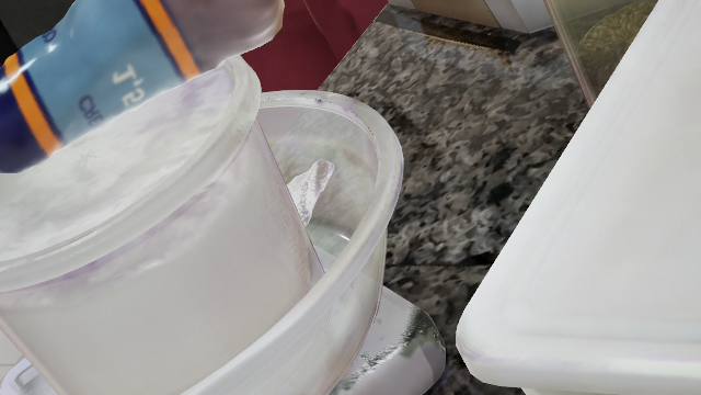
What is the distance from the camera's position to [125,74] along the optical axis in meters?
0.577

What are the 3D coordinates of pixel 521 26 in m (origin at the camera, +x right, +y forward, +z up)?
(0.098, 0.856, 0.097)

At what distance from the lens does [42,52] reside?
22.68 inches

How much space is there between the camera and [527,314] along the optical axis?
452mm

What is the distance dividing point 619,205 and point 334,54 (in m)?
2.047

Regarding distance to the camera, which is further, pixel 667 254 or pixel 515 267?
pixel 515 267

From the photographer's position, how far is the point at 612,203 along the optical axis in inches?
18.91

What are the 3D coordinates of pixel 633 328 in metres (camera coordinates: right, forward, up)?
(0.081, 0.428, -0.037)

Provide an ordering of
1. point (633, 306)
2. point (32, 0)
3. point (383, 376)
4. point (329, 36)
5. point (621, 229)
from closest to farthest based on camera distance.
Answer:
point (633, 306) → point (621, 229) → point (383, 376) → point (32, 0) → point (329, 36)

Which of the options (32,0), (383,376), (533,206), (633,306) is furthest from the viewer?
(32,0)

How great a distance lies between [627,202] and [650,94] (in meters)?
0.061

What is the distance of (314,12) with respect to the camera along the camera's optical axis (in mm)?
2464

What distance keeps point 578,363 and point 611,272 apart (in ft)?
0.121

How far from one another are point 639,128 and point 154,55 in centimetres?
18.8

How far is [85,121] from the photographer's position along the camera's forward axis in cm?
58.1

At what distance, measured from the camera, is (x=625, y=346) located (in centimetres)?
42.5

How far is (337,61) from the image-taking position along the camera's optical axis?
251.6cm

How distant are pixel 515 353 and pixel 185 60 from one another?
208mm

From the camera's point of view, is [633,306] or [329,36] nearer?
[633,306]

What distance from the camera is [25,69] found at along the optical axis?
1.874 feet

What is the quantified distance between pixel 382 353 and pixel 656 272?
0.638 feet

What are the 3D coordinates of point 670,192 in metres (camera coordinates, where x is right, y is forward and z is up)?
(0.101, 0.472, 0.002)

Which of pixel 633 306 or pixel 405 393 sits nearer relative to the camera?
pixel 633 306
